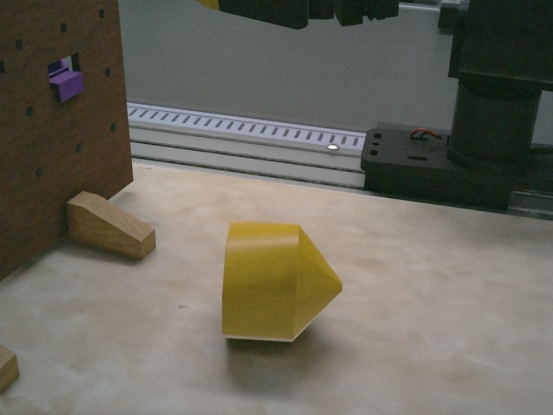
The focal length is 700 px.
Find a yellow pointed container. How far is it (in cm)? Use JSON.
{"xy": [281, 255], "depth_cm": 36.3}
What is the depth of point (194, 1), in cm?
109.1
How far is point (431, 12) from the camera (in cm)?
109.9
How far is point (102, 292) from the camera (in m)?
0.427
